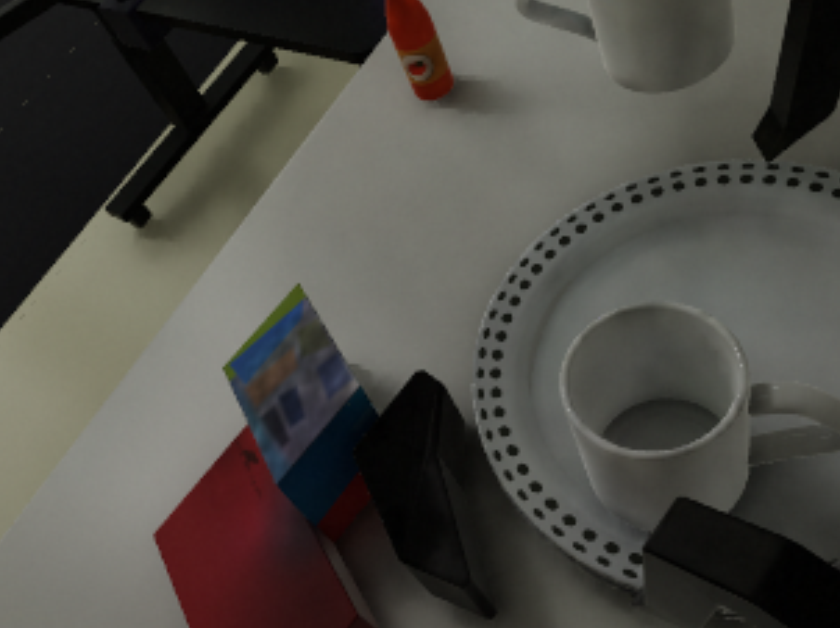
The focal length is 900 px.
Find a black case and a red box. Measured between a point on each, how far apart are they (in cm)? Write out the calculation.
Black case: at (396, 454), depth ≈ 47.2 cm
Red box: at (282, 593), depth ≈ 46.9 cm
Difference across the image ≈ 9.3 cm
Depth difference = 47.2 − 46.9 = 0.3 cm
Distance = √(difference across the image² + depth difference²) = √(9.3² + 0.3²) = 9.3 cm
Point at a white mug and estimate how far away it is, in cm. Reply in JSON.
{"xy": [660, 48], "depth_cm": 49.6}
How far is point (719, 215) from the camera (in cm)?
52.2
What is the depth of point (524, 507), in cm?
45.4
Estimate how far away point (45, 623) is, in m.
0.56
